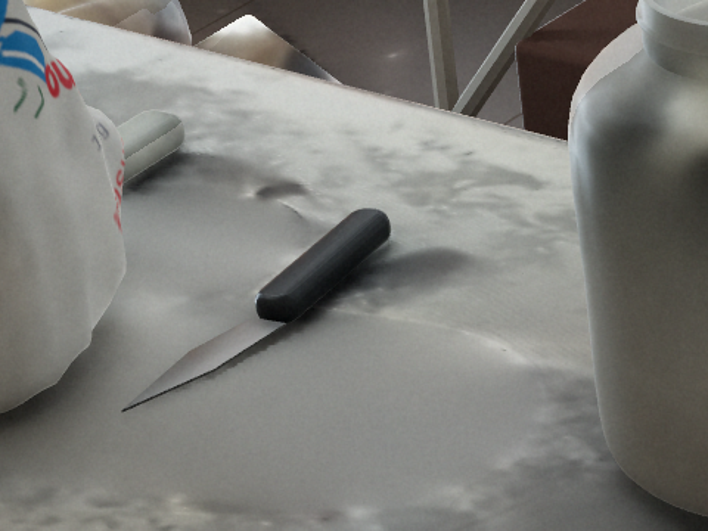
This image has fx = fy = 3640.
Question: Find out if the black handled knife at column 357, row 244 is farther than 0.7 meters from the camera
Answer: Yes.

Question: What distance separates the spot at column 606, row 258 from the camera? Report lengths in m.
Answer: 1.31 meters.

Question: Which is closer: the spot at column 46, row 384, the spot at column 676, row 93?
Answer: The spot at column 676, row 93.

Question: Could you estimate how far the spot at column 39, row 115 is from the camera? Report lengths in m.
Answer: 1.49 meters.

